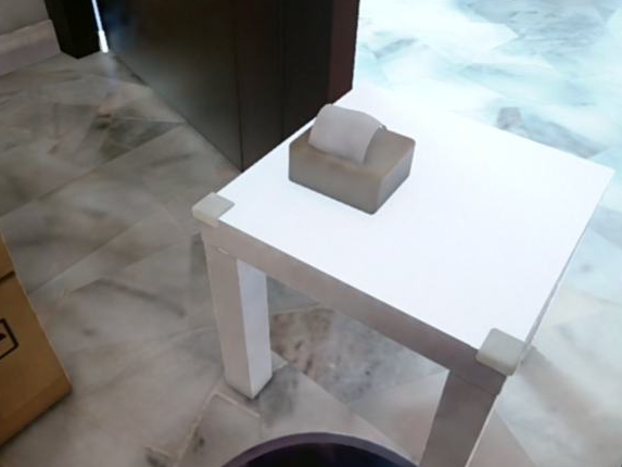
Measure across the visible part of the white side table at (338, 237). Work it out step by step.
Actual span ≈ 34.7 cm
Opposite edges: (229, 184), (536, 335)
Apparent span = √((536 − 229)² + (335 − 184)²) = 342 px
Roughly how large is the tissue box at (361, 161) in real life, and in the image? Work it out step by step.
Actual span ≈ 12.5 cm
Opposite edges: (299, 135), (405, 180)
Apparent span = √((405 − 299)² + (180 − 135)²) = 115 px
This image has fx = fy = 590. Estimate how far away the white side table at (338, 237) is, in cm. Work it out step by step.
Depth = focal length × actual span / apparent span = 590 × 34.7 / 342 = 59.9 cm
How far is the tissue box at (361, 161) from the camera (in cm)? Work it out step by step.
Depth = focal length × actual span / apparent span = 590 × 12.5 / 115 = 64.1 cm
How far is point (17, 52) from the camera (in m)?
1.469
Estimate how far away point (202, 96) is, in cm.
120.3
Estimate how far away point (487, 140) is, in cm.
72.6
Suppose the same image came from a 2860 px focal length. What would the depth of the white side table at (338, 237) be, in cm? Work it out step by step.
Depth = focal length × actual span / apparent span = 2860 × 34.7 / 342 = 290.2 cm
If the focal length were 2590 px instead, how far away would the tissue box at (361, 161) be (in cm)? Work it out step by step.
Depth = focal length × actual span / apparent span = 2590 × 12.5 / 115 = 281.5 cm
